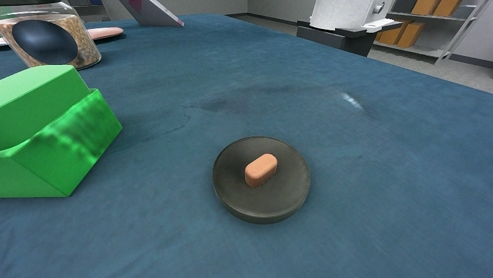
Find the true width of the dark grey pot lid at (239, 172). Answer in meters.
Looks like 0.055 m.
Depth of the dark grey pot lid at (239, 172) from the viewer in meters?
Looks like 0.105 m.
